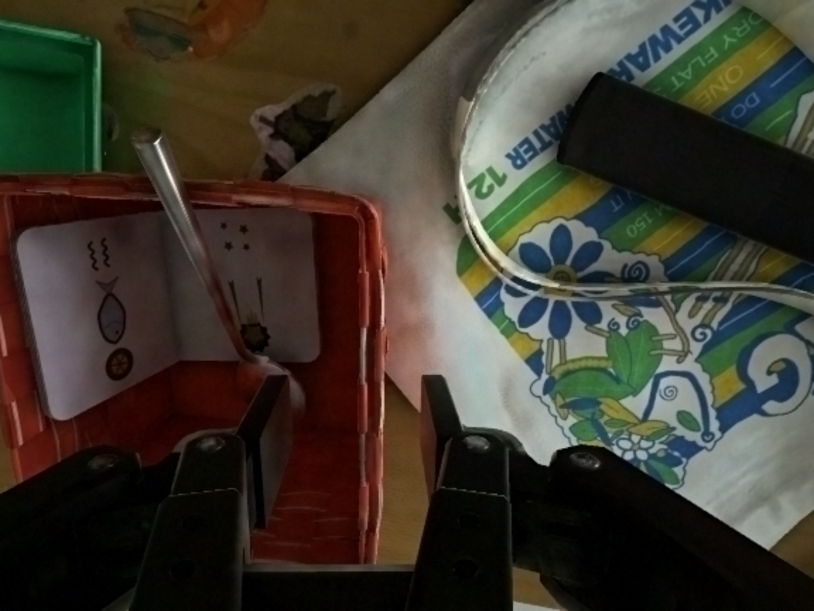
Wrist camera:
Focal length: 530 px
Right or left: which way to slide the gripper toward the silver spoon?
Answer: left
Give the two-axis move, ignoring depth, that centers the gripper on pixel (112, 224). Measure in m.
Answer: 0.099 to the left, 0.043 up
Pixel (264, 330) is on the left or the right of the end effector?
Answer: left
0.04 m forward along the gripper axis — would that still leave it short of the silver spoon? (Y/N)
Answer: Y
What is the projected distance from the fingertips to pixel (264, 330) along the approach direction (m)? Leave out the unit.
Answer: 0.094
